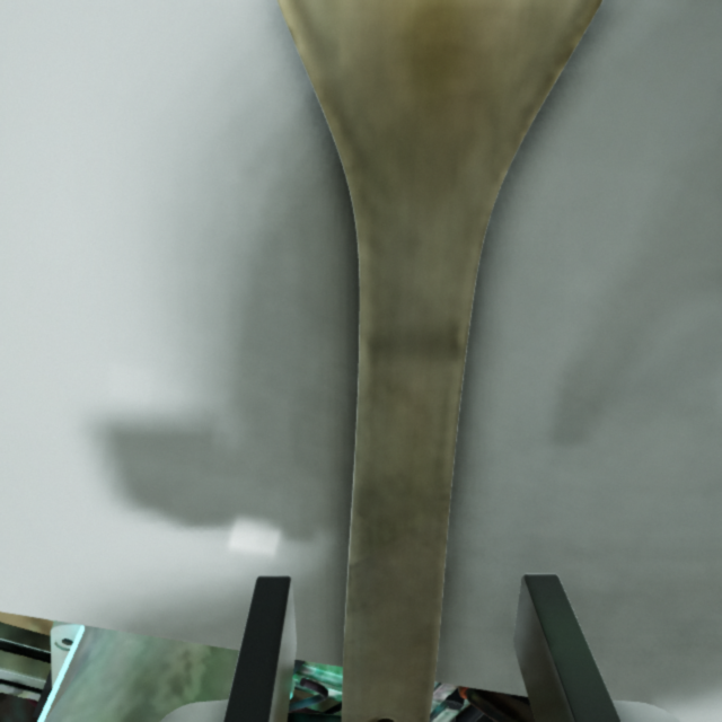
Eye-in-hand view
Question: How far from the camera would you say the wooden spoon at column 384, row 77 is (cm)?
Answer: 8.4cm

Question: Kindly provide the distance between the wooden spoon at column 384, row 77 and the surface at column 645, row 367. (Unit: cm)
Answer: 8.0cm

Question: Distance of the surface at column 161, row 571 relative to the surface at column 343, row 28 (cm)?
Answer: 14.1cm

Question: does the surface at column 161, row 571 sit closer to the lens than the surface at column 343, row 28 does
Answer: no

